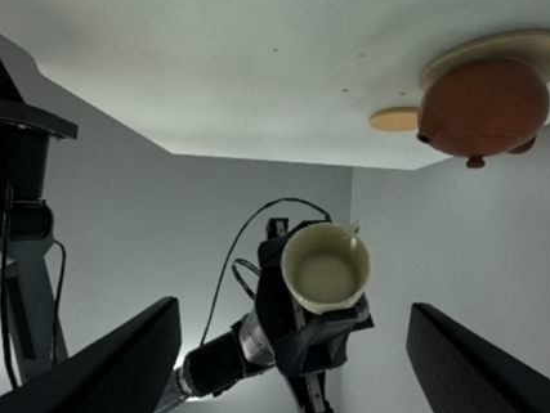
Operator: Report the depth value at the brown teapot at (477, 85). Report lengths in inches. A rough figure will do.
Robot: 8
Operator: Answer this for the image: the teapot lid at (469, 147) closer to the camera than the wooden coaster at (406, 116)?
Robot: Yes.
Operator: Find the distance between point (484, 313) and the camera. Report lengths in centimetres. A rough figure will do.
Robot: 46
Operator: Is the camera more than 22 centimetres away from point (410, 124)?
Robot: Yes.
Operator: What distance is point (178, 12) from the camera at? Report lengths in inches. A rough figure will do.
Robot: 8
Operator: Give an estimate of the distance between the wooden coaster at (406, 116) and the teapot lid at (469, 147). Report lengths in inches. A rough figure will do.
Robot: 5
